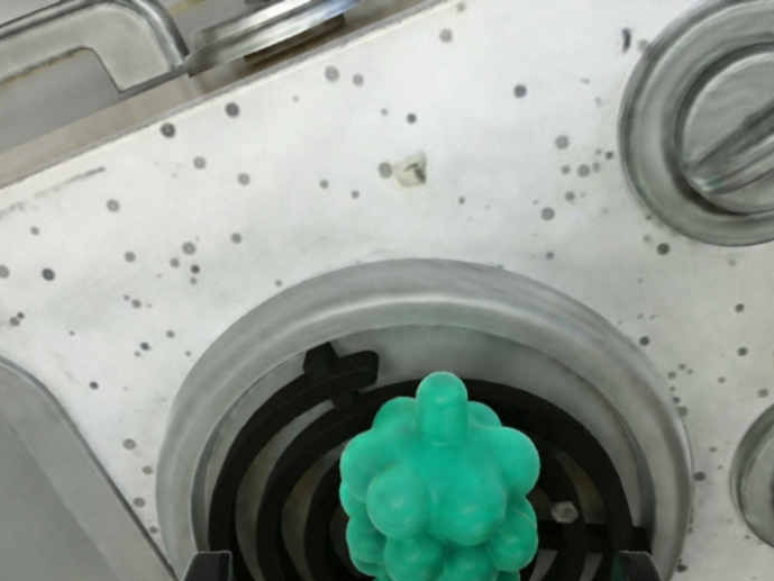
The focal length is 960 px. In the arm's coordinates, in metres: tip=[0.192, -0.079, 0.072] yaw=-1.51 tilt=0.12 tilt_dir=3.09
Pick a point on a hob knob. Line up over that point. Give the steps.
Hob knob: pixel (731, 142)
Where the gripper would land: (426, 468)
Error right in the picture ≈ 0.061 m
Error up in the picture ≈ 0.073 m
Picture right, in the arm's axes = (cos(yaw), sin(yaw)) = (cos(-1.51), sin(-1.51)) = (0.061, -0.998)
Picture up, in the arm's axes = (-sin(yaw), cos(yaw)) = (0.998, 0.061)
Move = error right · picture right + error up · picture up = 0.061 · (0.061, -0.998) + 0.073 · (0.998, 0.061) = (0.077, -0.056) m
Target = tip + move = (0.192, -0.079) + (0.077, -0.056) = (0.269, -0.135) m
Length of the move = √(0.077² + (-0.056)²) = 0.095 m
Already lined up (within 0.02 m)? 0.095 ≥ 0.02, so no
